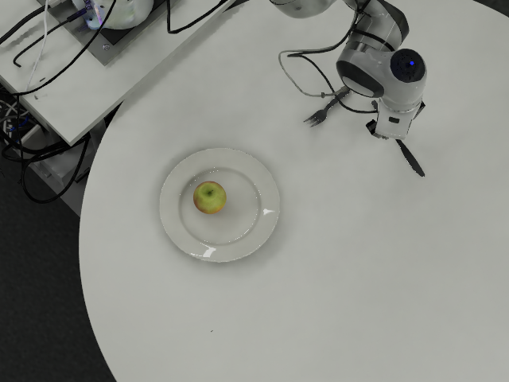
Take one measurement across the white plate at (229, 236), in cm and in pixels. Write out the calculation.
Actual size ≈ 25.3 cm
Opposite edges: (159, 205), (279, 205)
Size in pixels = 279 - 159 = 120 px
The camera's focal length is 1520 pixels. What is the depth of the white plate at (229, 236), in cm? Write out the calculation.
Distance = focal length × actual size / size in pixels = 1520 × 25.3 / 120 = 320.5 cm
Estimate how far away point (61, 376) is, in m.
3.855
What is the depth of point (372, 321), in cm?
312.8
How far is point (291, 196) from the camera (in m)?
3.228
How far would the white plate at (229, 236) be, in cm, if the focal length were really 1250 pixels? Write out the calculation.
Distance = focal length × actual size / size in pixels = 1250 × 25.3 / 120 = 263.5 cm
